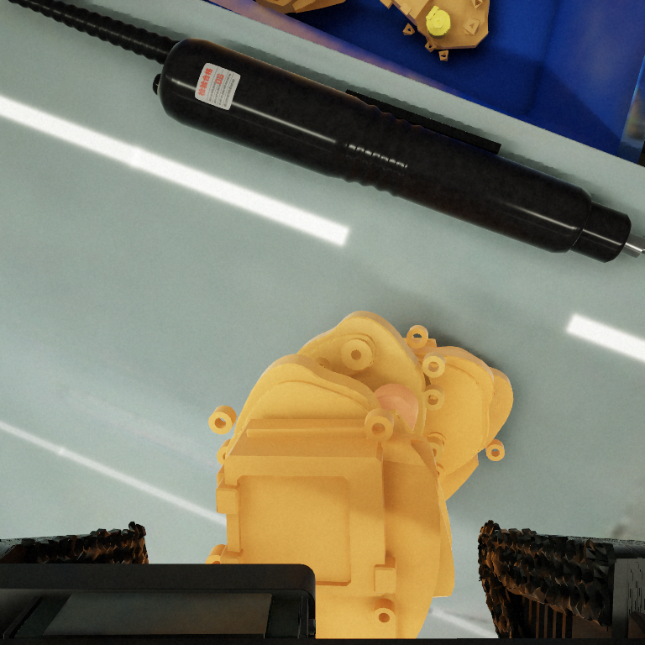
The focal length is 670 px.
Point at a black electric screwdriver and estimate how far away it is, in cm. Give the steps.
Position in the image: (500, 189)
Endpoints: (389, 194), (417, 114)
Size in pixels = √((417 − 389)² + (194 − 114)²) = 85 px
Actual size ≈ 3.6 cm
Depth = focal length × actual size / size in pixels = 670 × 3.6 / 85 = 28.4 cm
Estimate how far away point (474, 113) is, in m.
0.30
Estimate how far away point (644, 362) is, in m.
0.31
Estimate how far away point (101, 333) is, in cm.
35.9
